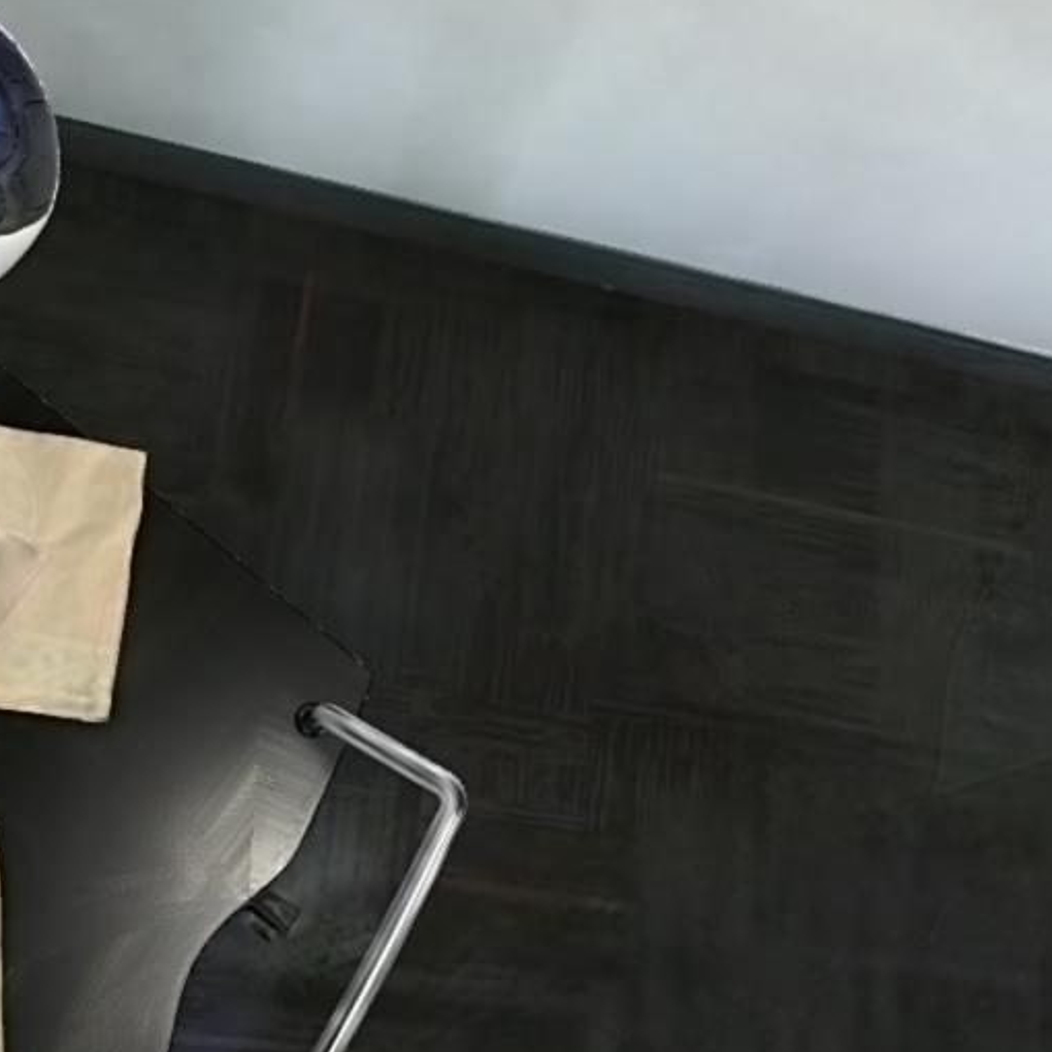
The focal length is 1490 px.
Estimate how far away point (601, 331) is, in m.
2.12
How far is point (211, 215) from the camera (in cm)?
200.6
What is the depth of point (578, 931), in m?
1.90
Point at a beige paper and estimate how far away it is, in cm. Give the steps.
Location: (11, 644)
Edge pixels: (6, 709), (49, 435)
Apparent size = sqrt((49 - 6)^2 + (709 - 435)^2) = 277 px
Actual size: about 16.3 cm
Depth = focal length * actual size / apparent size = 1490 * 16.3 / 277 = 87.7 cm
